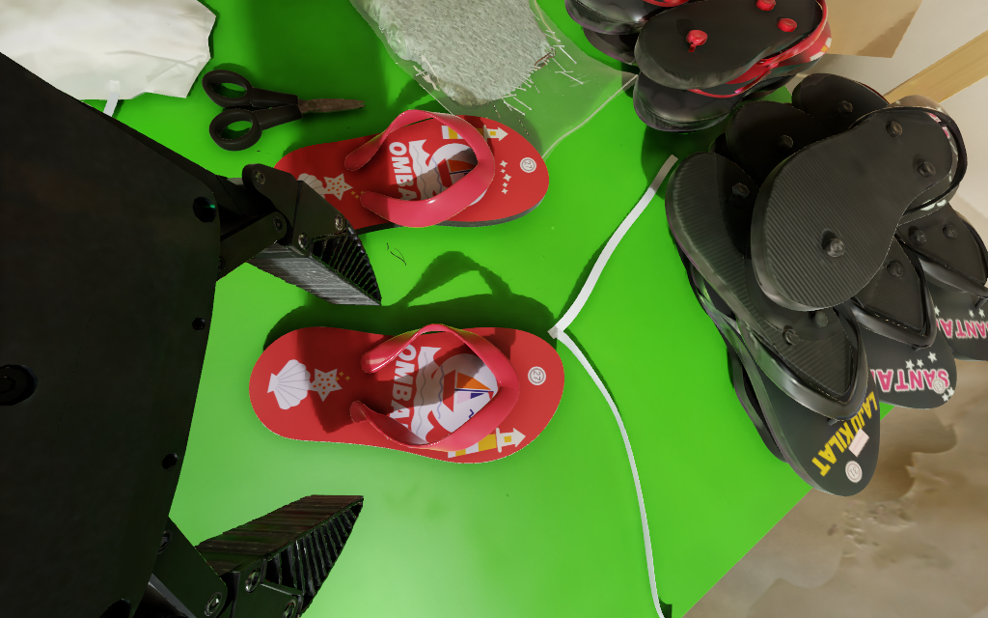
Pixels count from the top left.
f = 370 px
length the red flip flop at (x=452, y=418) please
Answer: Approximately 0.171 m.
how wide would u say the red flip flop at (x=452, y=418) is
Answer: Approximately 0.065 m.
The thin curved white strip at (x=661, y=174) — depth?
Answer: Approximately 0.302 m.
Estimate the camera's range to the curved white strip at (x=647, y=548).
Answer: Approximately 0.231 m.
